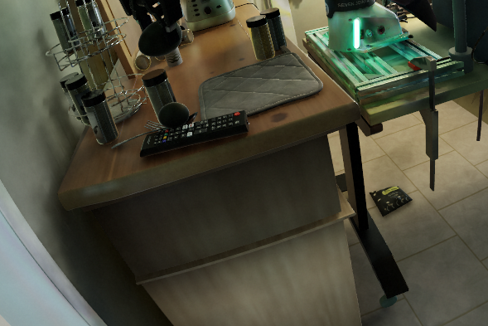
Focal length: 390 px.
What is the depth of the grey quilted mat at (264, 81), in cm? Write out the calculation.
Actual size: about 21.1 cm
Endpoints: (199, 103), (308, 67)
Size in the image = sqrt((308 - 199)^2 + (103 - 67)^2) = 115 px
Distance from the camera = focal length * actual size / size in the image = 390 * 21.1 / 115 = 71.6 cm
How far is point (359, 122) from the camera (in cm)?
91.8
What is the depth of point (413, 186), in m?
1.662
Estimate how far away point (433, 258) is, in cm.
128.8
